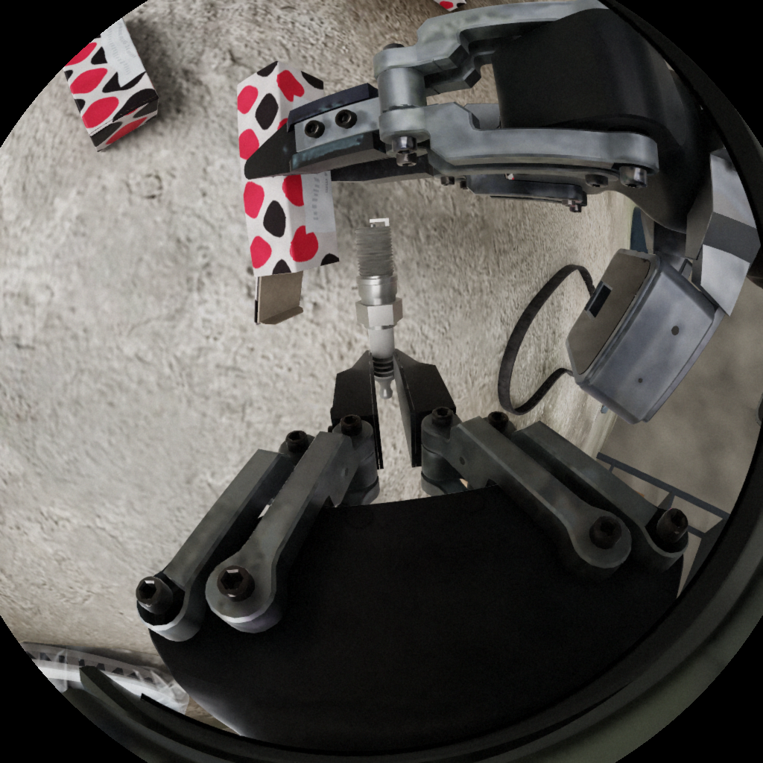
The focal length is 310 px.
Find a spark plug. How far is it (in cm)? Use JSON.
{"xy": [378, 275], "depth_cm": 10.7}
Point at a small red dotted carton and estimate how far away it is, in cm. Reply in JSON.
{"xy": [279, 203], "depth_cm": 9.0}
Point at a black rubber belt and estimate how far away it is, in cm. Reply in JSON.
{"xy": [586, 276], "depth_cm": 47.7}
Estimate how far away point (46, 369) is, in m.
0.09
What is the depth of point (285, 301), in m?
0.13
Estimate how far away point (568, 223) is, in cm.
38.6
